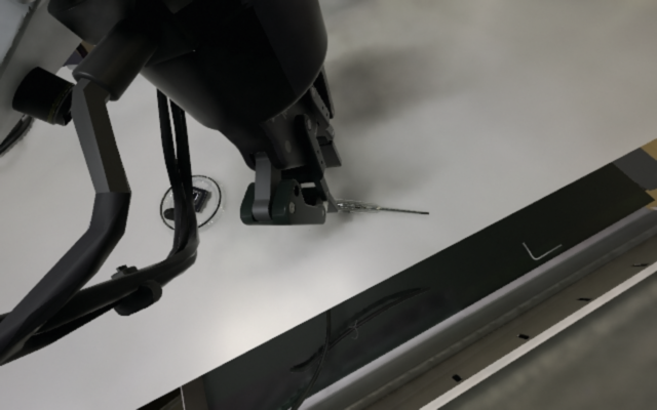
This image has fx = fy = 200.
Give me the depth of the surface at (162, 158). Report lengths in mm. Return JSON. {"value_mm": 306}
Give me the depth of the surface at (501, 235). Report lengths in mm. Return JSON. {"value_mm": 372}
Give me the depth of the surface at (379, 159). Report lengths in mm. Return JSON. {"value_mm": 294}
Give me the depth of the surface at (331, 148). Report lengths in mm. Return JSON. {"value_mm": 186}
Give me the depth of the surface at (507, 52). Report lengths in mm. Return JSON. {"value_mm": 364}
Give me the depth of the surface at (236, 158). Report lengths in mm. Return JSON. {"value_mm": 302}
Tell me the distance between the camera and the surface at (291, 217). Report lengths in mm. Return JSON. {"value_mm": 97}
